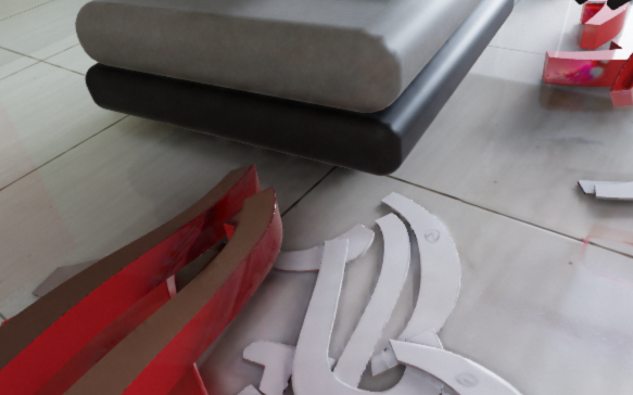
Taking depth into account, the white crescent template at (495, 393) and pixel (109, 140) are 26 inches apart.
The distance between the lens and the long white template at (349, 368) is 17 inches.
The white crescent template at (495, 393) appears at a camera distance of 16 inches.
